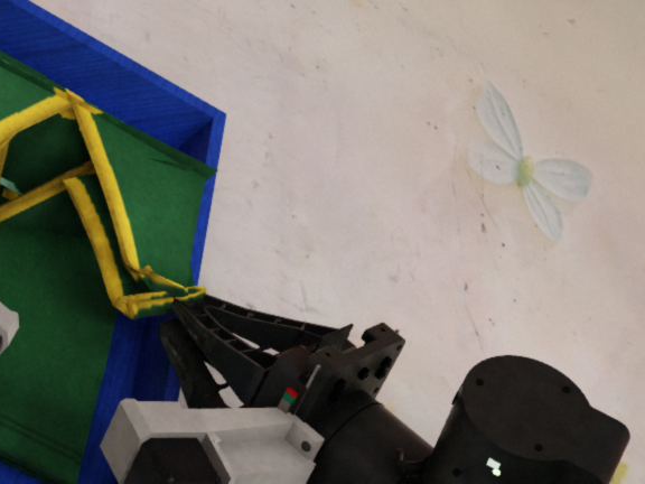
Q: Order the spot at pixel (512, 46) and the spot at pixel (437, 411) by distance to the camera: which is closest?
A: The spot at pixel (437, 411).
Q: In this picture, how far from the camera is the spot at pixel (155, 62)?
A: 108.9 centimeters.
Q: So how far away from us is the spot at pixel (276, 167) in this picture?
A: 111.2 centimeters.
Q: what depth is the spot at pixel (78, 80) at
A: 102.5 centimeters.
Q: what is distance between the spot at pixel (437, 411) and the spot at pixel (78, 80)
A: 28.5 centimeters.
